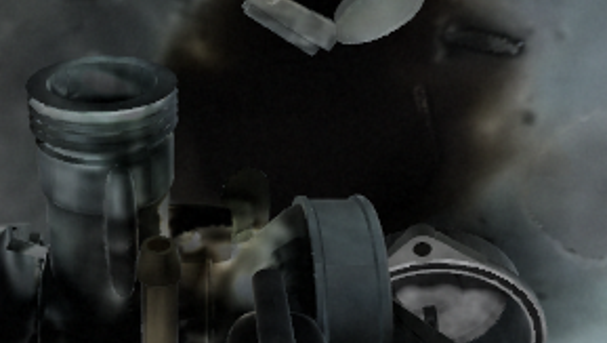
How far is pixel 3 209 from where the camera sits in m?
0.195

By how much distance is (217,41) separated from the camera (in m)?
0.196

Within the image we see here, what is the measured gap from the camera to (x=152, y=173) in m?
0.124

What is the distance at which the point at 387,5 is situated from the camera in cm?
18.4

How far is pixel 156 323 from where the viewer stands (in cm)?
12.3

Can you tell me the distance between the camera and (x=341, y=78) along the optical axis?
0.672ft

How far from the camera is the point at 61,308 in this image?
0.434 feet

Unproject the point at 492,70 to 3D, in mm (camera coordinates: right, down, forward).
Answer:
(44, -24, 204)

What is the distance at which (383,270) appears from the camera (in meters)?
0.133

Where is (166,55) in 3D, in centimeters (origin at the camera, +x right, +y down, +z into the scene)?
(-3.3, -2.8, 19.6)

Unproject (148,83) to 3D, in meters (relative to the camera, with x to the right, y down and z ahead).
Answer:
(-0.025, -0.014, 0.131)

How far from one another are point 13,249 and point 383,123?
10.6 centimetres

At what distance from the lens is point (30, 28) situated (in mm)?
174
